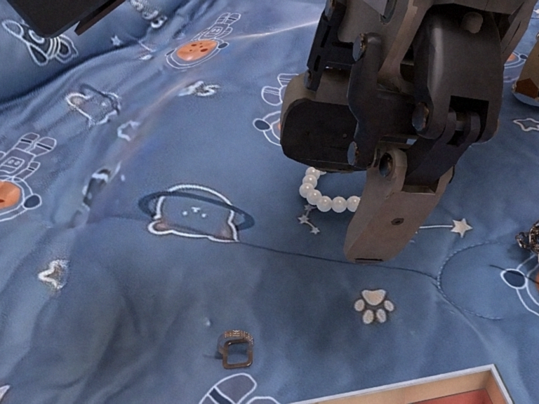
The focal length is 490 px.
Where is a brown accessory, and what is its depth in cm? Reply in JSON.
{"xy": [248, 339], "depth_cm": 22.9}
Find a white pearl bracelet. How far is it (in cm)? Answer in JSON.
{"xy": [304, 189], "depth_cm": 31.9}
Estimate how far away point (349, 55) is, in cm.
19.4
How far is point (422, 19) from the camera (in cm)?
13.2
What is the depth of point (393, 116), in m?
0.150
